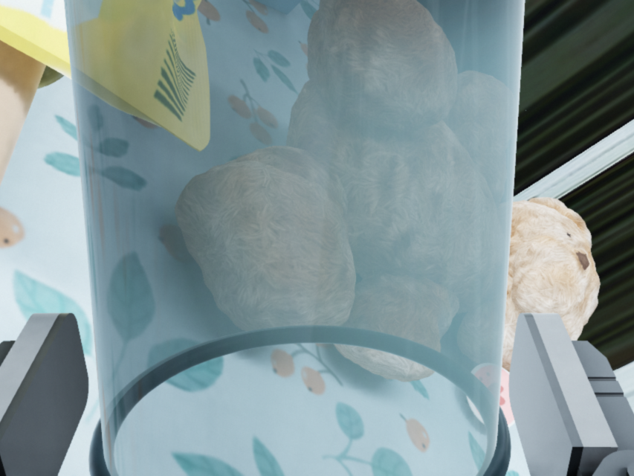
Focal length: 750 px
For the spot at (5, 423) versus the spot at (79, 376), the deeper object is the spot at (79, 376).
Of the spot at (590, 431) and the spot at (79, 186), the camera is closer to the spot at (590, 431).
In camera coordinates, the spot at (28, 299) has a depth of 315 mm.
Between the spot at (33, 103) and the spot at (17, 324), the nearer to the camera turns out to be the spot at (17, 324).
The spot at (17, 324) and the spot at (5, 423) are 205 mm apart.
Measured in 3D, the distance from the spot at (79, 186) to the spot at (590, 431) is 311 mm.
